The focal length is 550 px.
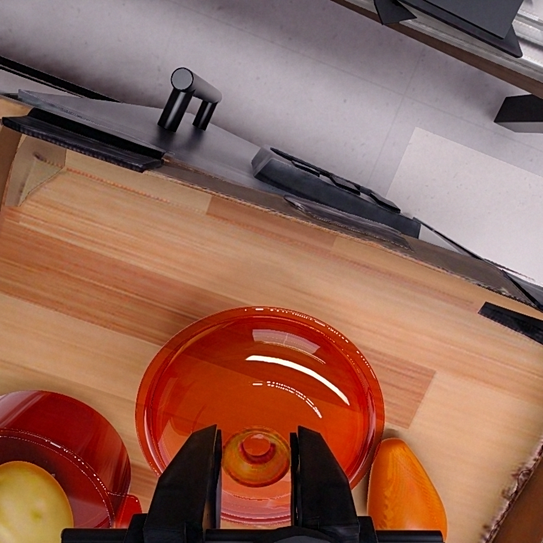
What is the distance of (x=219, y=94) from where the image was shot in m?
0.492

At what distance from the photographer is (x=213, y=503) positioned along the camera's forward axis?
6.36 inches

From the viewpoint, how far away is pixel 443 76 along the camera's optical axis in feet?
2.337

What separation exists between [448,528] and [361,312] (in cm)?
11.7

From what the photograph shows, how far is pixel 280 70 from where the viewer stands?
70.8cm

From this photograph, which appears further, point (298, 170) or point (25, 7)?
point (25, 7)

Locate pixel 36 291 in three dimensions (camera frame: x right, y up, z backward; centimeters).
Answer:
(-9.7, -0.8, -22.9)

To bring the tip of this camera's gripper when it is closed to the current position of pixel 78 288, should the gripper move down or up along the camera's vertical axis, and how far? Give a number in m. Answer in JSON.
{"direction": "up", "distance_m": 0.053}

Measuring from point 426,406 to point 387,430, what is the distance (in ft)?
0.068

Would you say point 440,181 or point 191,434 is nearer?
point 191,434

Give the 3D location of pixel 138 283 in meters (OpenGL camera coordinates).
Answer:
(-0.055, -0.005, -0.229)

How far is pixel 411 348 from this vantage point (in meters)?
0.238

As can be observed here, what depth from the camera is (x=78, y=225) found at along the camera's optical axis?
222 millimetres

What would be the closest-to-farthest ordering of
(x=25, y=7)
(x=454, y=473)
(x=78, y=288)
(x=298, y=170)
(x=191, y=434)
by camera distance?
(x=191, y=434) < (x=78, y=288) < (x=454, y=473) < (x=298, y=170) < (x=25, y=7)

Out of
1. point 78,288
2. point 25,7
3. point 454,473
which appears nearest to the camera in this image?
point 78,288

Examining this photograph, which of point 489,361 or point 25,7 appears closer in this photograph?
point 489,361

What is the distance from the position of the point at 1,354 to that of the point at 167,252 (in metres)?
0.085

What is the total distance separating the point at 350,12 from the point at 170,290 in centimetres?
58.6

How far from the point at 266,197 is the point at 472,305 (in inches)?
3.88

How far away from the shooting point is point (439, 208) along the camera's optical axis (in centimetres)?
75.7

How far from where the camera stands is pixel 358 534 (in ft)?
0.438

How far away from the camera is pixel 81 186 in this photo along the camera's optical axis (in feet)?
0.715

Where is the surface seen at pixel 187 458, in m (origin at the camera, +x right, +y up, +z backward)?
(-0.024, -0.054, -0.159)

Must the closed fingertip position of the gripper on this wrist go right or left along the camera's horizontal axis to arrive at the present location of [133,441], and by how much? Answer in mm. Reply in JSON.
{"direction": "left", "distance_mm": 57}

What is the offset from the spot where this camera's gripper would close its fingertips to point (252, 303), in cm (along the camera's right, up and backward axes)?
(-0.3, 4.7, -5.3)

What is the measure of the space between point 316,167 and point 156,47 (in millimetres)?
342

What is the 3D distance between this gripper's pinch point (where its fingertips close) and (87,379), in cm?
9.7
